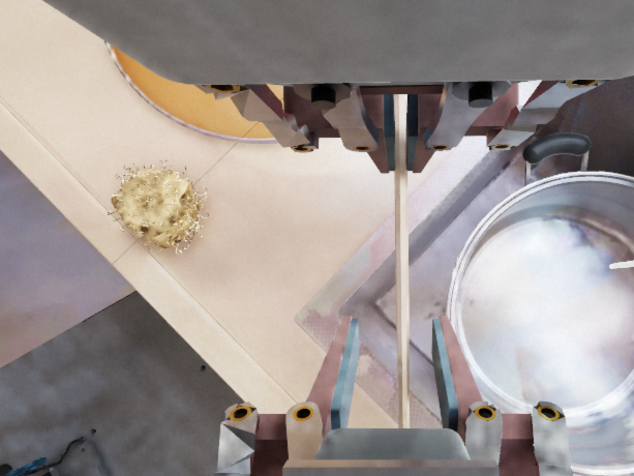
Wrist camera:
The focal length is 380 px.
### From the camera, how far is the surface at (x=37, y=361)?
808 mm

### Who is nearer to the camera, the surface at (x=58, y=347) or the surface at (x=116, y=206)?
The surface at (x=116, y=206)

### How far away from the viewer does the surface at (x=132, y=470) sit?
742 mm

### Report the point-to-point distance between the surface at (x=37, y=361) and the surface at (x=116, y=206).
626 mm

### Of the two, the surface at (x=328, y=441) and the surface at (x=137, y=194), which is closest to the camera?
The surface at (x=328, y=441)

